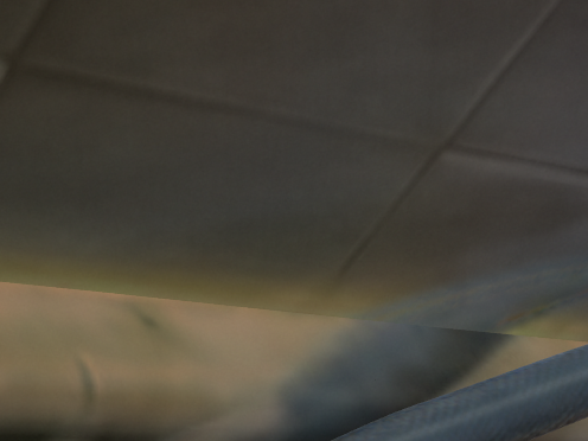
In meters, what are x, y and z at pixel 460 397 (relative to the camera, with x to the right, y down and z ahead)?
(0.034, 0.036, 0.336)

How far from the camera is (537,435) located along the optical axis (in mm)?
343

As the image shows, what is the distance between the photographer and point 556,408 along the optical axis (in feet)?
1.123

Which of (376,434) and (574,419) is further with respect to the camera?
(574,419)

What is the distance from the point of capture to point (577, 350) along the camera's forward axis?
1.160ft

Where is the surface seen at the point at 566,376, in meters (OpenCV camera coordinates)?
(0.057, 0.032, 0.345)

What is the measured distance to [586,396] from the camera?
0.346 metres

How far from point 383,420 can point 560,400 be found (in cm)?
3.9

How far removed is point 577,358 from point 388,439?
0.050m

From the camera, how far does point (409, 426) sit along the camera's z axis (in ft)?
1.075

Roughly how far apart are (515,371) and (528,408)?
0.010m

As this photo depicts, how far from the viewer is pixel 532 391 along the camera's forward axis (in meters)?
0.341

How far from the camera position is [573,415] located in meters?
0.346

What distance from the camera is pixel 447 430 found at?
1.081 feet

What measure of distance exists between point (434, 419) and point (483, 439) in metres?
0.012

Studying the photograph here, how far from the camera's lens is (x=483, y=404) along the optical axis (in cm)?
33.5

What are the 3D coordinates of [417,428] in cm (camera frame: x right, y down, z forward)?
(2.4, 4.1, 32.8)
